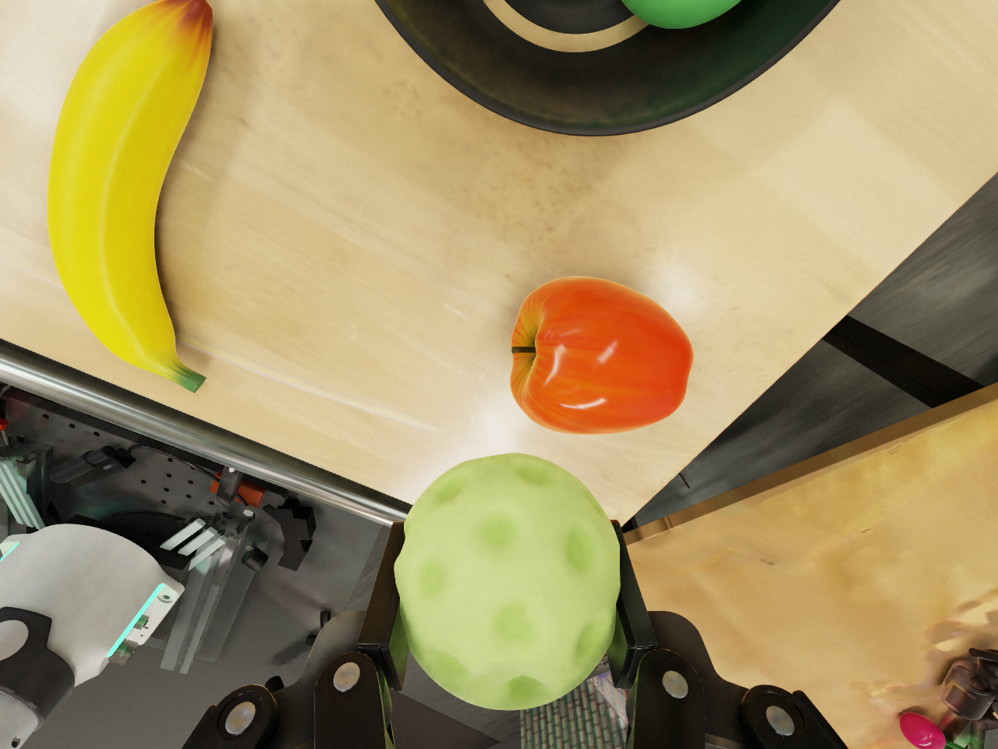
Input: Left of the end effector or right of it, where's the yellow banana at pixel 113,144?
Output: left
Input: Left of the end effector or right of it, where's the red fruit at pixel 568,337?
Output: right
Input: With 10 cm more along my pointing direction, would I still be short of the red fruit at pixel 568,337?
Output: No.
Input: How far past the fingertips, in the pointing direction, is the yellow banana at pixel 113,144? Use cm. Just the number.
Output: 10.3
